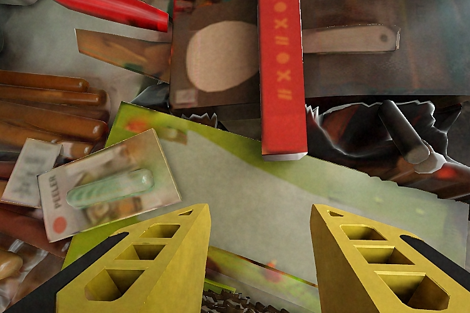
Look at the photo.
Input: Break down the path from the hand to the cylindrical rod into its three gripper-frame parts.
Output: 0.107 m right, 0.007 m up and 0.077 m forward
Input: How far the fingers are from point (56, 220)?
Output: 0.214 m
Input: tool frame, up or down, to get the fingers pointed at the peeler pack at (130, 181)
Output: down
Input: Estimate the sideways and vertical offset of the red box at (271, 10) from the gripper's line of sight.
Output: 0.005 m right and 0.085 m up
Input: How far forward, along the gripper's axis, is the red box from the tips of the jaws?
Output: 0.106 m
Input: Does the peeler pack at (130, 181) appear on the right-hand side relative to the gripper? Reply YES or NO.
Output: NO
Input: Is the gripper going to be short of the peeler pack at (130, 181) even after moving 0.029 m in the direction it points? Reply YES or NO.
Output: YES
